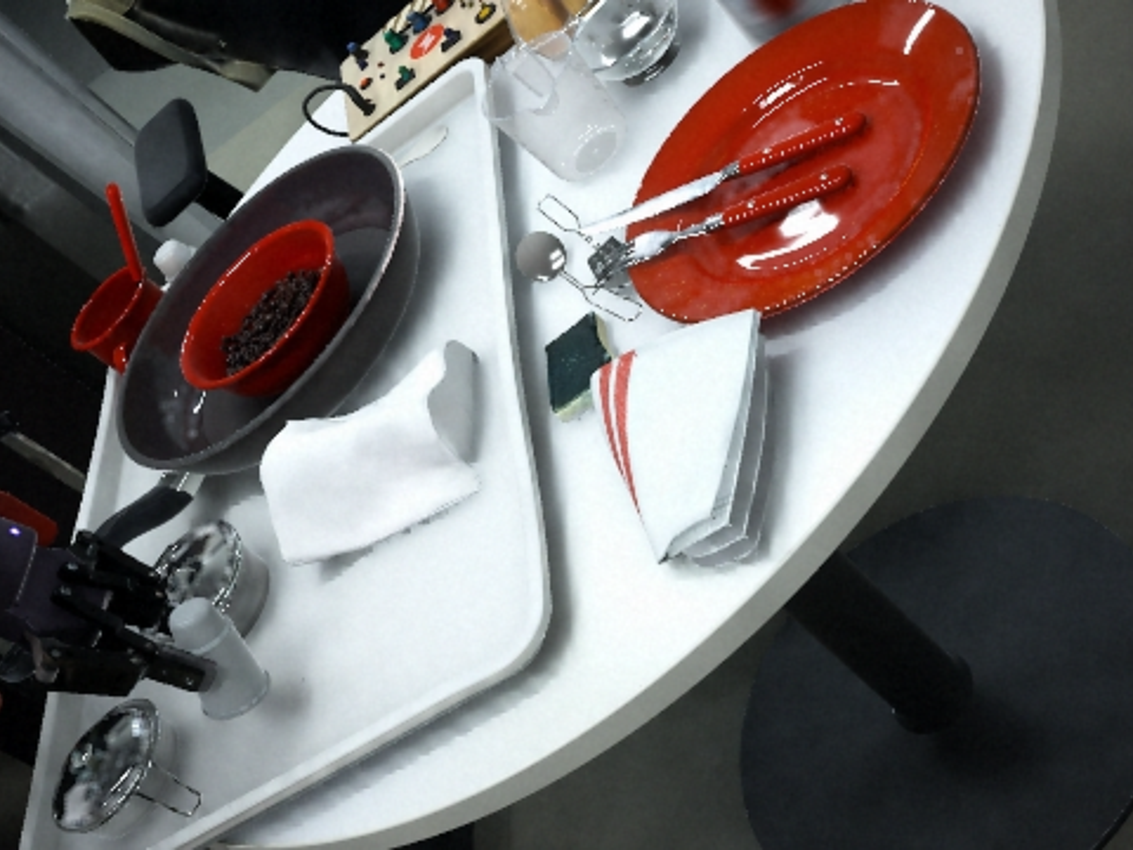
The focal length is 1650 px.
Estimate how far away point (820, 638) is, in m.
1.530
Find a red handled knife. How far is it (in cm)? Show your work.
Location: (775, 152)
Edge pixels: (580, 231), (866, 118)
Apparent size = √((866 - 580)² + (231 - 118)²) = 308 px
True size ≈ 21.1 cm
Distance = focal length · true size / apparent size = 1650 · 21.1 / 308 = 113.0 cm
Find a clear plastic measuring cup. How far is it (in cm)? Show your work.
Location: (555, 86)
Edge pixels: (510, 54), (597, 172)
Apparent size = √((597 - 510)² + (172 - 54)²) = 147 px
True size ≈ 11.0 cm
Distance = focal length · true size / apparent size = 1650 · 11.0 / 147 = 123.5 cm
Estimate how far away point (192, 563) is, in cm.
116.9
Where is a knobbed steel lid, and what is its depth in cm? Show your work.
Location: (114, 754)
Edge pixels: (61, 830), (143, 706)
Apparent size = √((143 - 61)² + (830 - 706)²) = 149 px
True size ≈ 9.5 cm
Distance = focal length · true size / apparent size = 1650 · 9.5 / 149 = 105.2 cm
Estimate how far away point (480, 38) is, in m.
1.406
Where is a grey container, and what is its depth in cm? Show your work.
Location: (234, 664)
Edge pixels: (189, 599), (246, 712)
Apparent size = √((246 - 189)² + (712 - 599)²) = 127 px
True size ≈ 7.9 cm
Distance = focal length · true size / apparent size = 1650 · 7.9 / 127 = 102.6 cm
